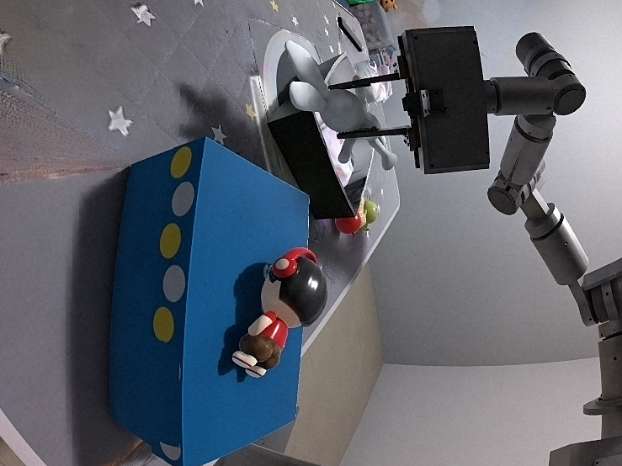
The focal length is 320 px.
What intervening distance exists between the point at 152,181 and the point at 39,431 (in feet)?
0.694

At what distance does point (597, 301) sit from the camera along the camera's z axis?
53.7 cm

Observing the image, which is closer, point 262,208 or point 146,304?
point 146,304

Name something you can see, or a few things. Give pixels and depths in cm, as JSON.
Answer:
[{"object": "white plush rabbit", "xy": [321, 99], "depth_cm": 32.3}]

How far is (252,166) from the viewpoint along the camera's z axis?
0.238m

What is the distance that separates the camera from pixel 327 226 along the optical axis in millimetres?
581

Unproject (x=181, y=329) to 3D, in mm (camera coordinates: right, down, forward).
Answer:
(-75, 57, 173)

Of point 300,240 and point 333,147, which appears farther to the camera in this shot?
point 333,147

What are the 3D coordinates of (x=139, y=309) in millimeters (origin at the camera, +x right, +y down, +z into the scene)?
(-116, 55, 196)

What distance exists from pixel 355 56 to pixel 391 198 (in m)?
0.472

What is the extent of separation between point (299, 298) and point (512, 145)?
0.449 metres

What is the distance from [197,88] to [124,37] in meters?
0.101

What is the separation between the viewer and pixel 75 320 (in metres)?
0.187

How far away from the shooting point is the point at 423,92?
295 mm

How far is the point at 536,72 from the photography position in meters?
0.315

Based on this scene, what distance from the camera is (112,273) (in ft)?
0.722

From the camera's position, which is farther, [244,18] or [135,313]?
[244,18]

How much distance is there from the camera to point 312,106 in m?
0.317
